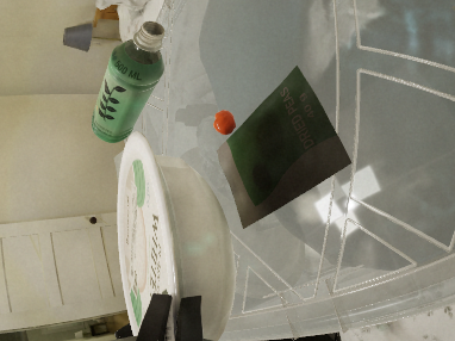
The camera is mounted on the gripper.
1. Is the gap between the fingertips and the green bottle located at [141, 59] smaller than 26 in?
yes
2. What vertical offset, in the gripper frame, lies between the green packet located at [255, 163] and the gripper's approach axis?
A correction of 2.2 in up.
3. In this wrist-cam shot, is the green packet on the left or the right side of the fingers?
The answer is right.
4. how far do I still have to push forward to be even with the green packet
Looks like 3.7 in.
